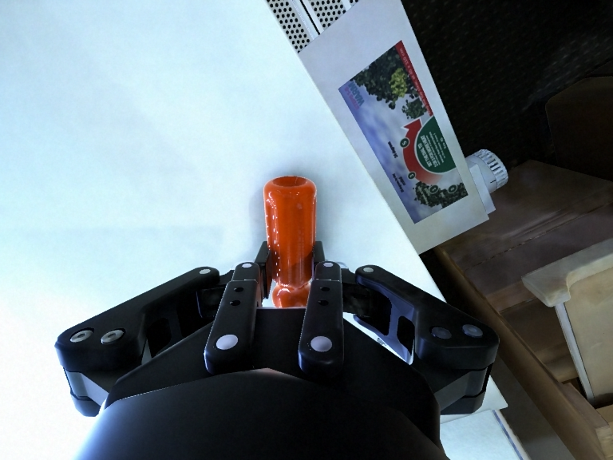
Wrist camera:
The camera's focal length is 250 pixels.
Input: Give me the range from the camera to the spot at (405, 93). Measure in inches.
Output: around 10.9in
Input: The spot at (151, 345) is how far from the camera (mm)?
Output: around 99mm
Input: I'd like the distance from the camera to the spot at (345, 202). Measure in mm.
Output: around 159mm
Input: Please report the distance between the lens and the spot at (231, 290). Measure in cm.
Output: around 9.3cm
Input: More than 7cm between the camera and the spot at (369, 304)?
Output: yes
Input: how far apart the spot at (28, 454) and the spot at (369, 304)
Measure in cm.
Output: around 36.4cm
